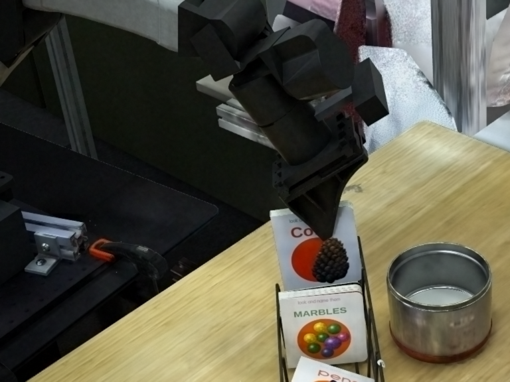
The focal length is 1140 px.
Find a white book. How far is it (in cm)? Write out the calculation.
Location: (331, 336)
Edges: (282, 331), (364, 320)
Span in the image = √((364 - 282)² + (331 - 320)²) = 83 px
Actual span ≈ 8.9 cm
Depth = focal length · actual span / span in the image = 1140 · 8.9 / 83 = 122.2 cm
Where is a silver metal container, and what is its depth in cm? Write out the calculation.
Location: (425, 327)
Edges: (439, 242), (439, 364)
Span in the image = 364 - 242 = 122 px
Actual span ≈ 14.1 cm
Depth = focal length · actual span / span in the image = 1140 · 14.1 / 122 = 131.8 cm
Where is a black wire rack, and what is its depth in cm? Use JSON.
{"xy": [380, 364], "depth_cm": 109.7}
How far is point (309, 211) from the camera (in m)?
1.205
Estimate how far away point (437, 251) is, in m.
1.296
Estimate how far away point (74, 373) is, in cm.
128.3
